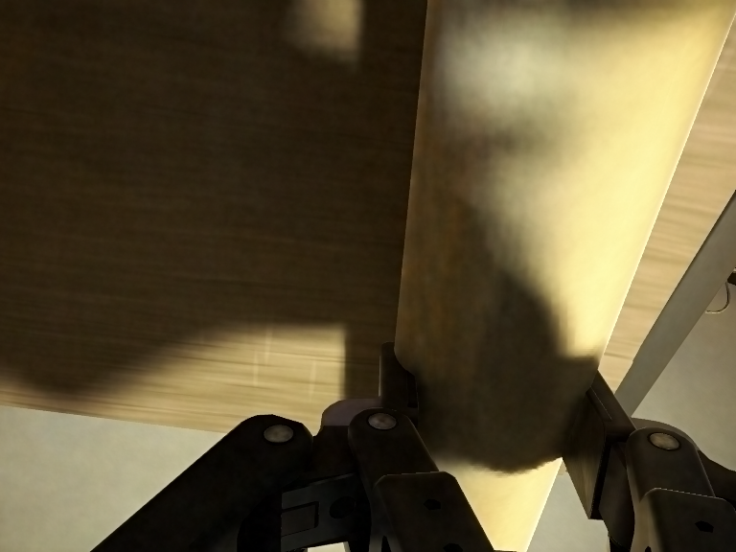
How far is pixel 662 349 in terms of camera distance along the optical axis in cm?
21.5

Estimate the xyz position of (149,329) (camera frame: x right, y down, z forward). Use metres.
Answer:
(-0.071, 0.017, 0.219)

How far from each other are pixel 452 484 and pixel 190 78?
0.368ft

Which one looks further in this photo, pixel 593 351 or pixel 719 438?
pixel 719 438

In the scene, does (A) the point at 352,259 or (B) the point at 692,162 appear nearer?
(B) the point at 692,162

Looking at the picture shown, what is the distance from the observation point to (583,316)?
122 mm

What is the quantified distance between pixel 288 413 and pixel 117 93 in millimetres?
130

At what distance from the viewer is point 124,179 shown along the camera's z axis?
179 mm

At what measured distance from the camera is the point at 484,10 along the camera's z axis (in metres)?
0.092

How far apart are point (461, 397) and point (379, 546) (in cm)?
4.5

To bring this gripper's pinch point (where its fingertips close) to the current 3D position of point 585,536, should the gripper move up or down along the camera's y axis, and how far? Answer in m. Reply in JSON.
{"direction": "down", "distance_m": 0.375}

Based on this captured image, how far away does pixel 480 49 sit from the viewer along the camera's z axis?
96mm

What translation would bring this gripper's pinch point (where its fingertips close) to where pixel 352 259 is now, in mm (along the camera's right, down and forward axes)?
(-33, -31, 25)

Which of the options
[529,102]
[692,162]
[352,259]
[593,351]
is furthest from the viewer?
[352,259]

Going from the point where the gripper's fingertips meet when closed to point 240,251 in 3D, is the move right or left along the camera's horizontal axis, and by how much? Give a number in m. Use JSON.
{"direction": "left", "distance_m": 0.065}

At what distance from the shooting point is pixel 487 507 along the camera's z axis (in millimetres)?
160

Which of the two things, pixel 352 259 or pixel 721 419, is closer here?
pixel 352 259

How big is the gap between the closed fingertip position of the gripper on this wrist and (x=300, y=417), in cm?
9.7

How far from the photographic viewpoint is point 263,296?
0.206 m

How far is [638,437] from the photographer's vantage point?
12.3cm

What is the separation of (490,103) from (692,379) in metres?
1.531

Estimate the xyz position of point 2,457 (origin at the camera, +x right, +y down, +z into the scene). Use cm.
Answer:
(-43.0, 21.3, 79.2)

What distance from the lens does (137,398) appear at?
24.4 centimetres

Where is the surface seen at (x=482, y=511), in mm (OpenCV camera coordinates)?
(27, 56, 161)

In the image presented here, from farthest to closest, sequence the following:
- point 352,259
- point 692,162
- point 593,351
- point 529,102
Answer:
point 352,259 > point 692,162 > point 593,351 > point 529,102

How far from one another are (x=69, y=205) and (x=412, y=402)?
0.375 ft

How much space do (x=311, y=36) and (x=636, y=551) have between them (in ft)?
0.394
